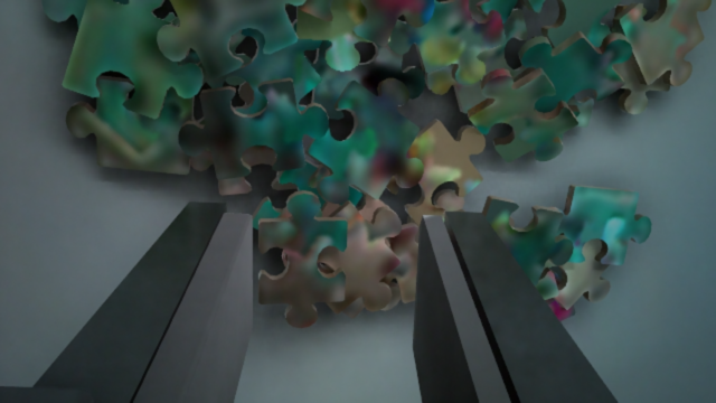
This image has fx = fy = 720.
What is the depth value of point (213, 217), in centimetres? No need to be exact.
Around 7 cm.
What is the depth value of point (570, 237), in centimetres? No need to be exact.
Around 12 cm.
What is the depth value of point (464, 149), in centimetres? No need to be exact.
Around 12 cm.
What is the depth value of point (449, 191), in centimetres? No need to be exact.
Around 12 cm.
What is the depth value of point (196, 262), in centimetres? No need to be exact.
Around 6 cm.
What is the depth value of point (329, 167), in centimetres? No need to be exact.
Around 11 cm.
